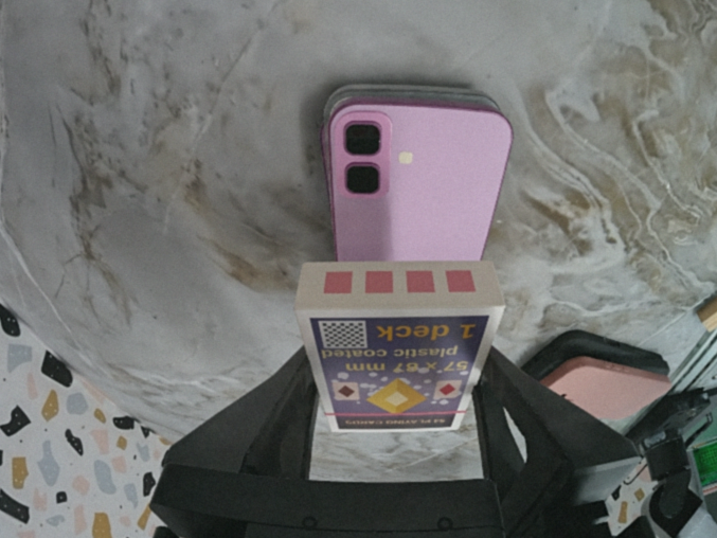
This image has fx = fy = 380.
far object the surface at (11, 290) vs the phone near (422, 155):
the surface at (11, 290)
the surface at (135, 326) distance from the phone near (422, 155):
10.9 inches
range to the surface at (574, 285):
8.6 inches
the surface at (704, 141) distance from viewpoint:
5.3 inches
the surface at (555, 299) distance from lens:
9.0 inches
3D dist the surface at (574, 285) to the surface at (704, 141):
4.9 inches
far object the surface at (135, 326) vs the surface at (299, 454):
the surface at (135, 326)
